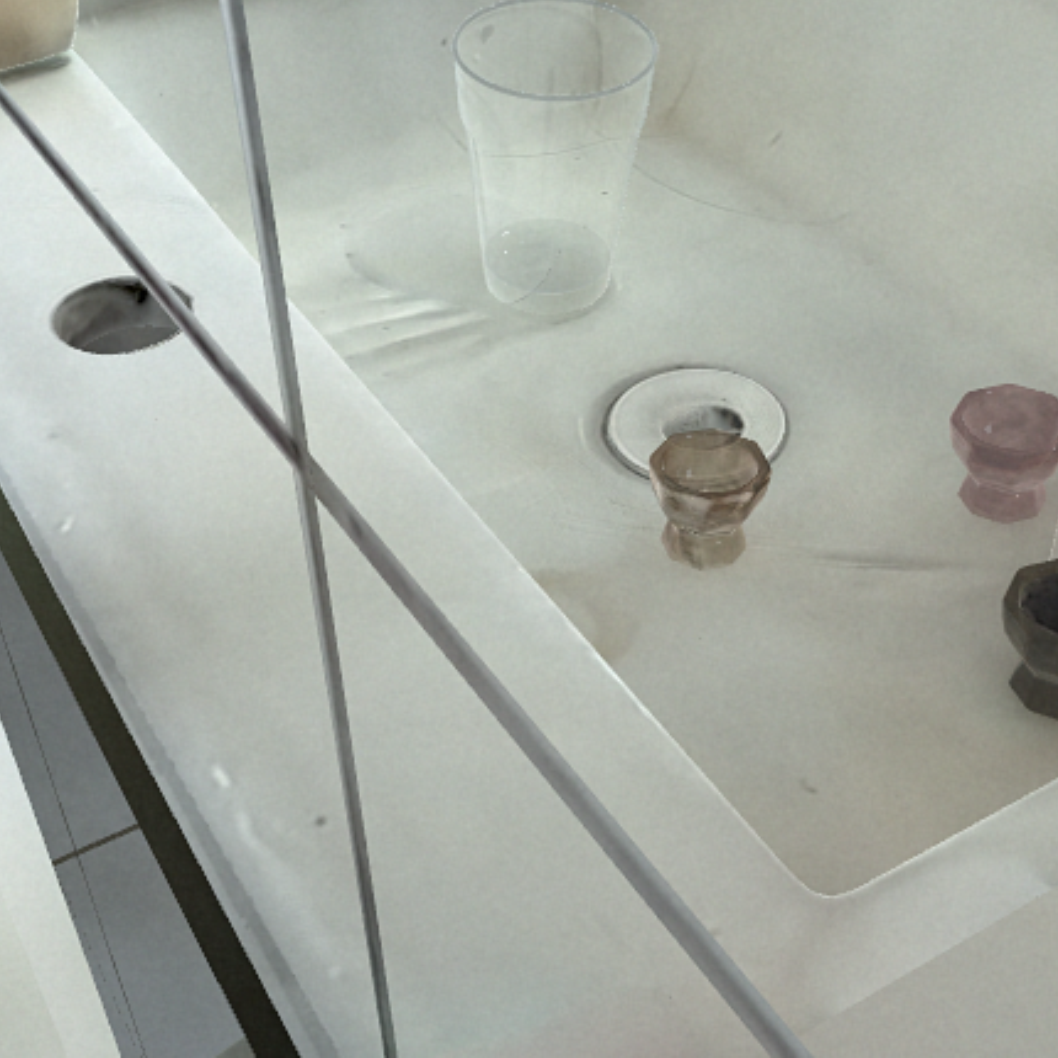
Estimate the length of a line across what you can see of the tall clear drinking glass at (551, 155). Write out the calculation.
Real size ≈ 5.8 cm
Edge pixels: (467, 155), (634, 155)
Size in the image = 634 - 467 = 167 px
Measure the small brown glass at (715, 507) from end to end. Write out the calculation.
Real size ≈ 4.1 cm
Edge pixels: (704, 430), (723, 563)
Size in the image = √((723 - 704)² + (563 - 430)²) = 134 px
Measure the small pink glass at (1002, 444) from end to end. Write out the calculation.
Real size ≈ 4.0 cm
Edge pixels: (971, 508), (1031, 389)
Size in the image = √((1031 - 971)² + (508 - 389)²) = 133 px
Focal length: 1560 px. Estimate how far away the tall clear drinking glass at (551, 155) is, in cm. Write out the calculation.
Depth = focal length · real size / size in the image = 1560 · 5.8 / 167 = 54.2 cm
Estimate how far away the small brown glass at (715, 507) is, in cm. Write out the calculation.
Depth = focal length · real size / size in the image = 1560 · 4.1 / 134 = 47.7 cm
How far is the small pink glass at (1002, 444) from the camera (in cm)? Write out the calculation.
Depth = focal length · real size / size in the image = 1560 · 4.0 / 133 = 46.9 cm
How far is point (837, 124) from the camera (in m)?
0.60
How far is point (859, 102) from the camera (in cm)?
59.4
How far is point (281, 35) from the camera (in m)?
0.62
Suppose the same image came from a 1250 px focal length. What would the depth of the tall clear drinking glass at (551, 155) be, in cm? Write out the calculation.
Depth = focal length · real size / size in the image = 1250 · 5.8 / 167 = 43.4 cm
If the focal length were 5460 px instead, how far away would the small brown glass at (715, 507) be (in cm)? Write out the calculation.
Depth = focal length · real size / size in the image = 5460 · 4.1 / 134 = 167.1 cm
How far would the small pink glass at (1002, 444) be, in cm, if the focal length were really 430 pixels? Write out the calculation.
Depth = focal length · real size / size in the image = 430 · 4.0 / 133 = 12.9 cm
